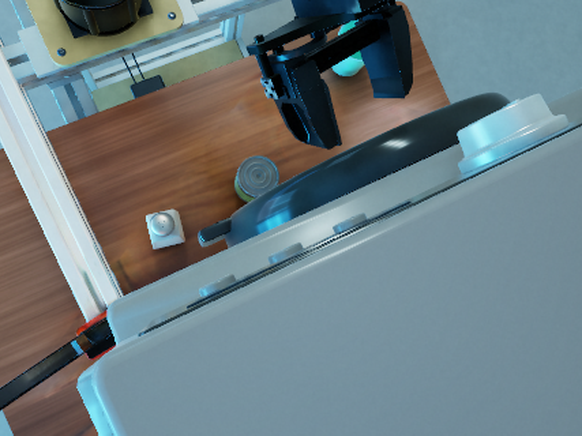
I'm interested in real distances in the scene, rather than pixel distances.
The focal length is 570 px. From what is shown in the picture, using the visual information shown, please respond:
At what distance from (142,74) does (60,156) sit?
664 mm

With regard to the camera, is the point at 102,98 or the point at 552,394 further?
the point at 102,98

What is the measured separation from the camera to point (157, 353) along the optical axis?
6.68 inches

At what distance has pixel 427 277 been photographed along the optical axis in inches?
7.29

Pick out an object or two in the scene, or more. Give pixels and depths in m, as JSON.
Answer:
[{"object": "washing machine dial", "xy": [479, 135], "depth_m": 0.244}, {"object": "white shaker", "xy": [164, 236], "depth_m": 0.581}]

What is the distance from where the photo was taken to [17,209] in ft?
2.062

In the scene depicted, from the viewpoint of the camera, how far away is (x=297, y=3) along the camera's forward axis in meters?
0.293

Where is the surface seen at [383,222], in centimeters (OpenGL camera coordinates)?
(3.0, -0.2, -18.7)

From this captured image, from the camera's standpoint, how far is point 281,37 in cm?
27.5

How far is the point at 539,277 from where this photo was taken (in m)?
0.192

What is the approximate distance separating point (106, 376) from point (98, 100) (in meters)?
1.181

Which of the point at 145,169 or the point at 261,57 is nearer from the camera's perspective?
the point at 261,57

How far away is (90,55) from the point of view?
1.984 ft

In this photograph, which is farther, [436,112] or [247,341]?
[436,112]

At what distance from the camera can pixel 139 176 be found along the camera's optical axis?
65.3 cm

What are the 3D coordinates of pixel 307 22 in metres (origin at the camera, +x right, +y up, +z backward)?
(0.008, 0.095, -0.280)

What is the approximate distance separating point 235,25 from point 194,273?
3.630 feet

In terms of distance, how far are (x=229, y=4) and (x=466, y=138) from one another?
0.474 meters
